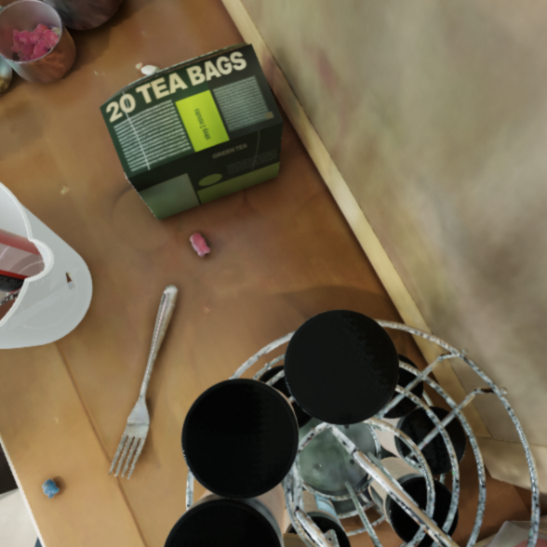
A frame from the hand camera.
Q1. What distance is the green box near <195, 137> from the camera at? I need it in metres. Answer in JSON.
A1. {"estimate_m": 0.364}

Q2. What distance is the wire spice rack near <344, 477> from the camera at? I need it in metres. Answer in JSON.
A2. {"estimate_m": 0.348}

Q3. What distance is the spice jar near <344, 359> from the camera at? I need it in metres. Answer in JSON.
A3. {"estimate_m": 0.160}

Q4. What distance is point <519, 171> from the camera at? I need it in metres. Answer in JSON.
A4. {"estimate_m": 0.199}

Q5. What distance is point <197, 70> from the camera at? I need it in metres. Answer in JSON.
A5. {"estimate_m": 0.372}

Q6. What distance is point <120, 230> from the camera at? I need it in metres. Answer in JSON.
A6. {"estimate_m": 0.434}

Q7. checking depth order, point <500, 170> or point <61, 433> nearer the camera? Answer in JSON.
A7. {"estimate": "point <500, 170>"}

